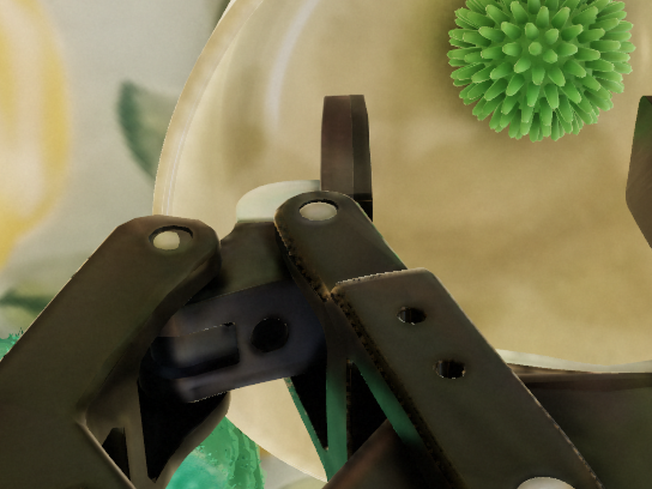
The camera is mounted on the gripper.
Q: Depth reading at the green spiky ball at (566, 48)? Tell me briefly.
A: Depth: 0.190 meters.
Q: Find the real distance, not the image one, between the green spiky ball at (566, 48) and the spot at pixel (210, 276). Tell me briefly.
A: The distance is about 0.102 meters.
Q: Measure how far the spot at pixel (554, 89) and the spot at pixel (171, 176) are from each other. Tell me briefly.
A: roughly 0.081 meters
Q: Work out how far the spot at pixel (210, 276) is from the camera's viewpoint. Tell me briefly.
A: 0.120 meters, roughly.
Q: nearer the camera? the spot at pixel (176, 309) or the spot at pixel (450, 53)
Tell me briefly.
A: The spot at pixel (176, 309) is nearer the lens.
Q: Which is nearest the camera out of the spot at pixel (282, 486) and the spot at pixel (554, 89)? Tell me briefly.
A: The spot at pixel (554, 89) sits closer.
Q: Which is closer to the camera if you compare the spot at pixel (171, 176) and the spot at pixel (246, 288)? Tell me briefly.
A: Should be the spot at pixel (246, 288).
